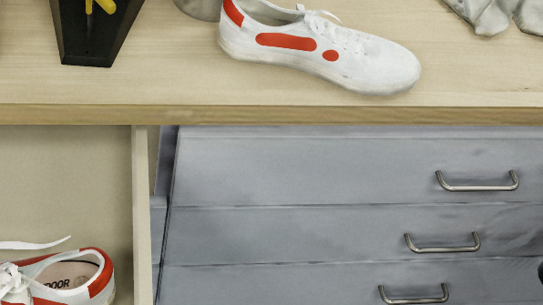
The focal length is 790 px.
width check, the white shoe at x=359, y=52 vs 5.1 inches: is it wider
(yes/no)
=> No
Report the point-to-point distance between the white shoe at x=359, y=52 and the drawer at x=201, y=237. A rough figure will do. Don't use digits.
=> Fourteen inches
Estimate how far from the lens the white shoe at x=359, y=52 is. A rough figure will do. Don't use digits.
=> Thirty-five inches
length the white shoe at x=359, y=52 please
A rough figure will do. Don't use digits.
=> Nine inches
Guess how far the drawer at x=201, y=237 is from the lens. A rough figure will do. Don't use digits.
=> Forty-one inches
